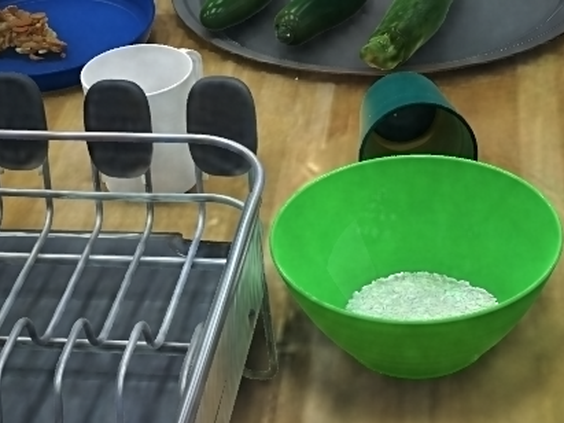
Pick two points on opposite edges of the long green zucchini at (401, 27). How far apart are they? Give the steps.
Physical size ≈ 3.6 cm
Opposite edges: (384, 15), (424, 42)
Size in the image = √((424 − 384)² + (42 − 15)²) = 48 px
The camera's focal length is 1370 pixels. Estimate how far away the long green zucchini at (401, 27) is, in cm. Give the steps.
Distance = focal length × physical size ÷ size in the image = 1370 × 3.6 ÷ 48 = 102.8 cm
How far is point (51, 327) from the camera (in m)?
0.722
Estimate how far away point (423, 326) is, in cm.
68.2
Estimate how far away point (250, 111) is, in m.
0.754
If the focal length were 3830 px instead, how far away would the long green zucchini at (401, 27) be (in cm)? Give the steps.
Distance = focal length × physical size ÷ size in the image = 3830 × 3.6 ÷ 48 = 287.2 cm
